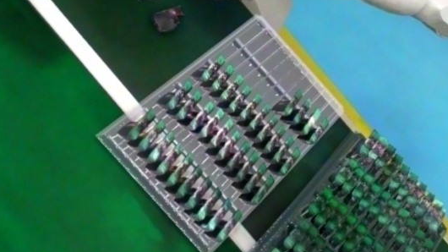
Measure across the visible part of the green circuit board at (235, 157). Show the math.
Physical size ≈ 8.0 cm
Endpoints: (218, 169), (249, 149)
Size in pixels = √((249 - 218)² + (169 - 149)²) = 37 px
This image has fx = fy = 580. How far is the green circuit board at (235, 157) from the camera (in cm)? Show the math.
Distance = focal length · physical size / size in pixels = 580 · 8.0 / 37 = 125.4 cm
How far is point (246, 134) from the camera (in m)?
1.292
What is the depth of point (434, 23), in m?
1.242
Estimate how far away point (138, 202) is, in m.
1.151
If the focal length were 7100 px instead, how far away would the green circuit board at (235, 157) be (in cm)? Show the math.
Distance = focal length · physical size / size in pixels = 7100 · 8.0 / 37 = 1535.1 cm
